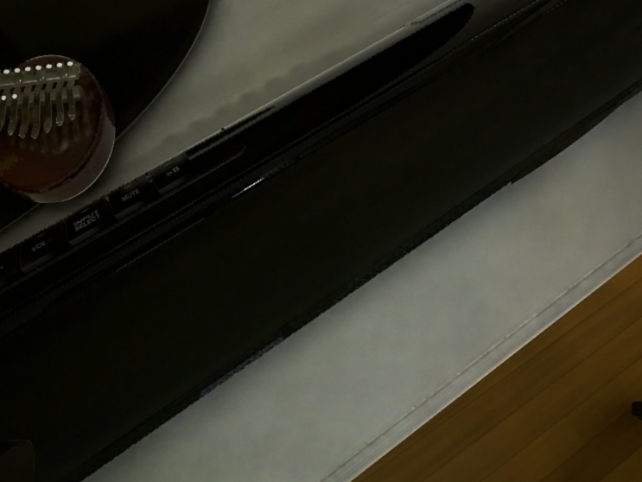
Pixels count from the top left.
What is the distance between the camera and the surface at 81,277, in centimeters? 10.5cm
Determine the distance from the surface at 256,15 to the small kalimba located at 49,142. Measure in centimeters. 13.5cm
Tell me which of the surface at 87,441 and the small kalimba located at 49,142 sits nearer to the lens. the surface at 87,441
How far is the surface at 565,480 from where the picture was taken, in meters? 0.748m
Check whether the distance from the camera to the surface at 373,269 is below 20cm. yes
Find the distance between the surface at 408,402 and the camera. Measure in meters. 0.175m
